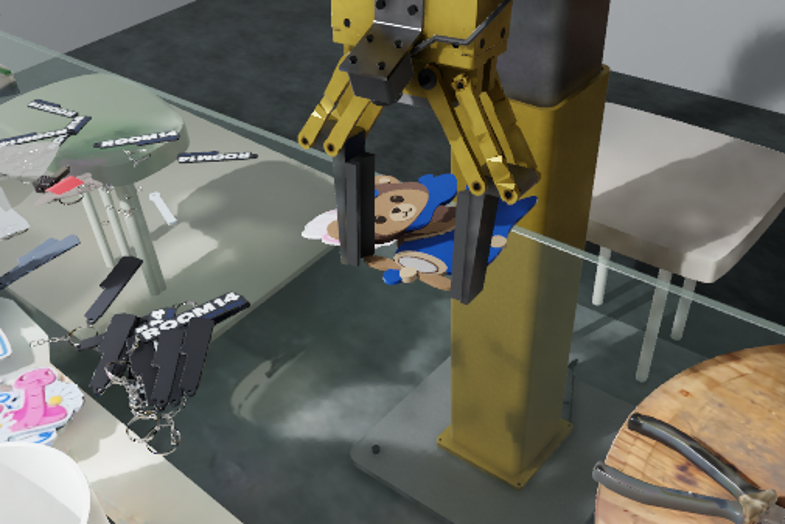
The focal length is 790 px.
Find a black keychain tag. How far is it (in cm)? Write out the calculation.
Location: (146, 140)
Opposite edges: (94, 147), (178, 134)
Size in pixels = sqrt((178 - 94)^2 + (147 - 134)^2) = 85 px
Actual size ≈ 9.8 cm
Distance from the camera = focal length * actual size / size in pixels = 790 * 9.8 / 85 = 91.1 cm
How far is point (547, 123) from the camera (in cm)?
97.3
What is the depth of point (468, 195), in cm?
42.7
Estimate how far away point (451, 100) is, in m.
0.401
